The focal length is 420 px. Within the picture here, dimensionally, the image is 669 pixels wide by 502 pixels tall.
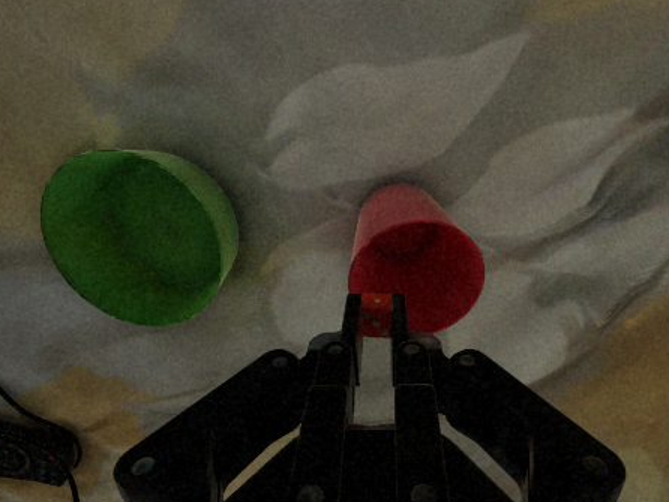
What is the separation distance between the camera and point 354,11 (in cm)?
25.2

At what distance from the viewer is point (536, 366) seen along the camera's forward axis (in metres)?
0.324

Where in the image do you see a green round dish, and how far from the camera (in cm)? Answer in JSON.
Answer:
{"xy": [162, 265], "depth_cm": 34.4}

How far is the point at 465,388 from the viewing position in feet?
0.449

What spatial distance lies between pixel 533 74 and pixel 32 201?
35.8 cm

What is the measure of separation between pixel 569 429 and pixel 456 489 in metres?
0.037

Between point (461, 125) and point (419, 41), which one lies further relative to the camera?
point (461, 125)

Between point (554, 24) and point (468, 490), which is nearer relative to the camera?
point (468, 490)

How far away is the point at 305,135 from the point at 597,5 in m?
0.201

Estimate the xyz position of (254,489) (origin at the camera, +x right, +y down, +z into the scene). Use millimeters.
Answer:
(-19, 58, 107)

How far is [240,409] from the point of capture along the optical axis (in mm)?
132

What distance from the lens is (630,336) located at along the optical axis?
330 mm

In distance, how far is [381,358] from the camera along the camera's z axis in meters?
0.358

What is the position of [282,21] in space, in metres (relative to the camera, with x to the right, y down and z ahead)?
(-0.029, -0.138, 0.257)

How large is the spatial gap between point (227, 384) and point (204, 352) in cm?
23.6

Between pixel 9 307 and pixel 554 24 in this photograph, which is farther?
pixel 9 307

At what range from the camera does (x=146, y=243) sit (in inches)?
13.35

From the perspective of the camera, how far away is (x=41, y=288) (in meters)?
0.357
